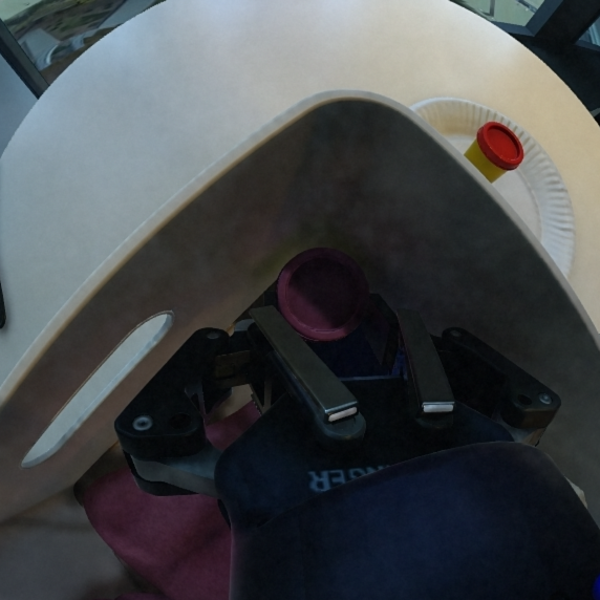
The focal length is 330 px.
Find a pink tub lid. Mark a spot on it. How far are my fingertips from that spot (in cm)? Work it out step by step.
Where the fingertips would meet: at (320, 307), depth: about 17.3 cm
Pink tub lid: at (328, 279), depth: about 16.6 cm
Ahead = object depth - fingertip depth = 16.6 - 17.3 = -0.7 cm
Right of the fingertips: about 0.4 cm
Down from the fingertips: about -1.4 cm
Total distance = sqrt(ahead^2 + right^2 + down^2) = sqrt((-0.7)^2 + 0.4^2 + (-1.4)^2) = 1.6 cm
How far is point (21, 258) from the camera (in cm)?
23.4
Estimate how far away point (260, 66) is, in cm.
26.5
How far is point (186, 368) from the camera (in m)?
0.098
